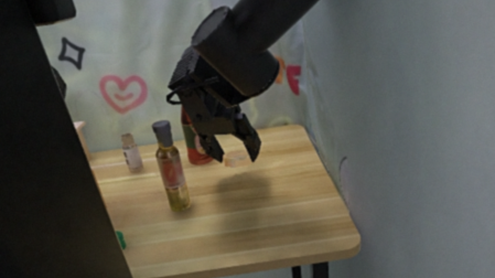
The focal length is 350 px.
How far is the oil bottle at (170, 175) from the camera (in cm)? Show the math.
Physical size ≈ 4.2 cm
Edge pixels: (162, 178), (183, 173)
Apparent size = √((183 − 162)² + (178 − 173)²) = 22 px
Distance = focal length × physical size ÷ apparent size = 350 × 4.2 ÷ 22 = 66.8 cm
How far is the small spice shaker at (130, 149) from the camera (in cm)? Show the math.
Physical size ≈ 10.2 cm
Edge pixels: (125, 133), (138, 172)
Apparent size = √((138 − 125)² + (172 − 133)²) = 41 px
Distance = focal length × physical size ÷ apparent size = 350 × 10.2 ÷ 41 = 87.1 cm
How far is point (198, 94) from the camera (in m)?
0.56
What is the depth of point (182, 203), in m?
0.71
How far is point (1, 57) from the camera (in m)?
0.28
